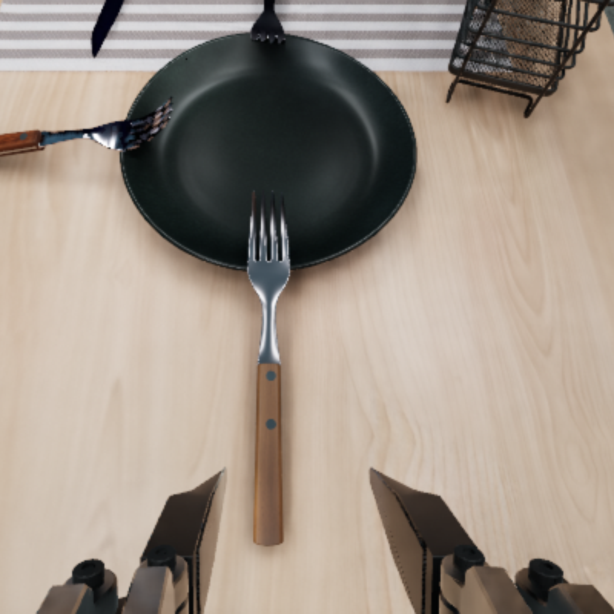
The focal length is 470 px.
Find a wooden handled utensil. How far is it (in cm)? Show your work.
Position in the image: (270, 465)
Endpoints: (268, 260), (268, 546)
Apparent size = 546 - 260 = 286 px
Real size ≈ 16.3 cm
Depth = focal length × real size / apparent size = 470 × 16.3 / 286 = 26.8 cm
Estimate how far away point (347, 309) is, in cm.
31.4
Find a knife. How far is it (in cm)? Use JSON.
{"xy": [106, 25], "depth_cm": 41.0}
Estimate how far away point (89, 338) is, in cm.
30.5
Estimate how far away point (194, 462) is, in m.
0.276
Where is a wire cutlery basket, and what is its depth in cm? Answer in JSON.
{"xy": [576, 26], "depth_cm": 30.4}
